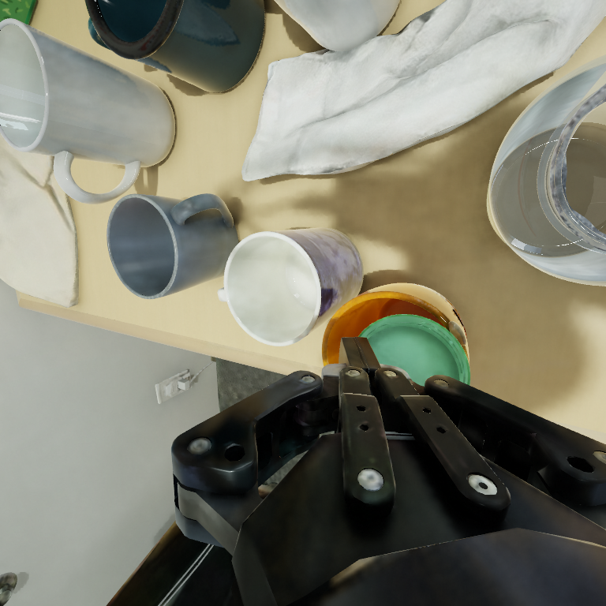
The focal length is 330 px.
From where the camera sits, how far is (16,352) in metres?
0.611

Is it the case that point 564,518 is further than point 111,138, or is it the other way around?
point 111,138

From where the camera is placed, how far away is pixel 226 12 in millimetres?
240

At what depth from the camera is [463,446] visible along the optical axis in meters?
0.086

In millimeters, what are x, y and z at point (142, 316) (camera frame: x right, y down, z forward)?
(-215, 18, 443)

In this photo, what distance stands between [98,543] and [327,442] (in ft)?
3.381

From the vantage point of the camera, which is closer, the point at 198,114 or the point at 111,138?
the point at 111,138

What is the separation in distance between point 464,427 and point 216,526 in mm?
92

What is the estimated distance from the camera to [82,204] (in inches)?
17.68

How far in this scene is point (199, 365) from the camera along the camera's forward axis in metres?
1.044

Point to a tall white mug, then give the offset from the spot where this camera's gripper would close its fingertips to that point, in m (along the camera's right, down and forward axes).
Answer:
(74,121), offset (-0.206, -0.171, 0.084)

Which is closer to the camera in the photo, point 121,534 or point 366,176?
point 366,176

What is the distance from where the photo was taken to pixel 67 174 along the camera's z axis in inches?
10.92

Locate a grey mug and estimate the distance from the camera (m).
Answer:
(158, 246), 0.342 m

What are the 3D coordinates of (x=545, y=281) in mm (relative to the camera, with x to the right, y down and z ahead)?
(168, -15, 229)

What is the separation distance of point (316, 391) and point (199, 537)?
5.4 cm

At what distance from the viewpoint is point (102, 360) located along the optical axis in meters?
0.761

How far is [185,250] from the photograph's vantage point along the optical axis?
271 millimetres

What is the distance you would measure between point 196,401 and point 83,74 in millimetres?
947
